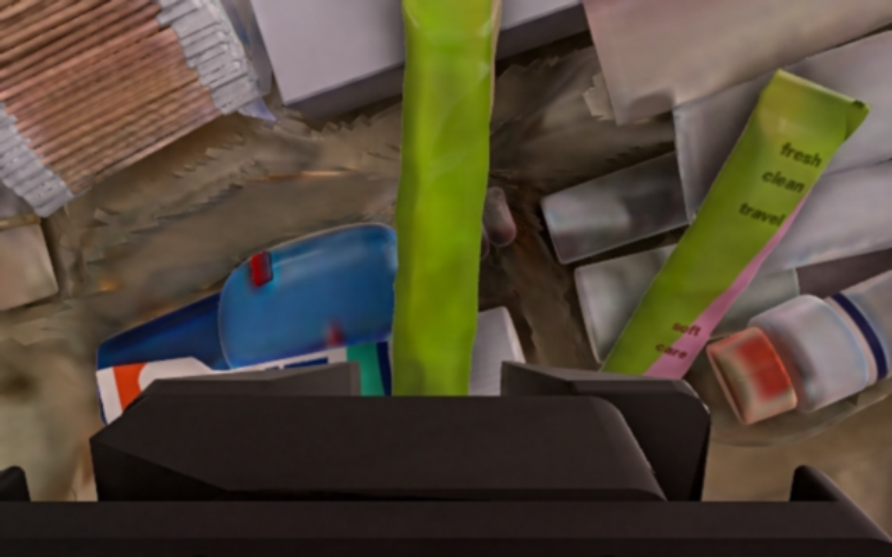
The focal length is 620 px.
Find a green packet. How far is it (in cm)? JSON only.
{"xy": [438, 63], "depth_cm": 16.1}
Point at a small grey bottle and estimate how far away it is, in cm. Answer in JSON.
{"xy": [647, 209], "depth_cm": 19.8}
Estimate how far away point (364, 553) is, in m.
0.061
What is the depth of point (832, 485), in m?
0.070
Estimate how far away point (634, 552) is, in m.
0.061
